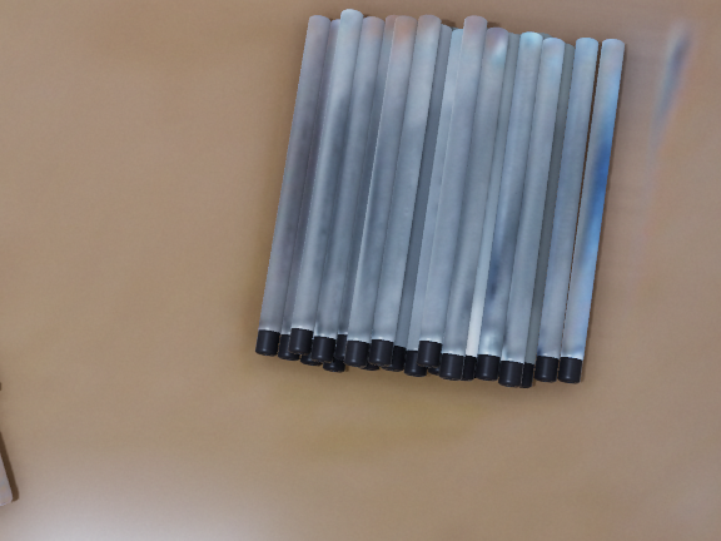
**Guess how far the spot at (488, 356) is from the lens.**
around 53.1 centimeters

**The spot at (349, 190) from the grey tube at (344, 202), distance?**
around 0.5 centimeters

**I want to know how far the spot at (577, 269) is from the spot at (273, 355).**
around 12.9 centimeters

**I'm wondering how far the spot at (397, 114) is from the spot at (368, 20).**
around 4.5 centimeters

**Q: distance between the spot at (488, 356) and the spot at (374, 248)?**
around 6.2 centimeters

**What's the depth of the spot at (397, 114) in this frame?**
around 54.4 centimeters

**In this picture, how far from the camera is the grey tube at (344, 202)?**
around 54.6 centimeters

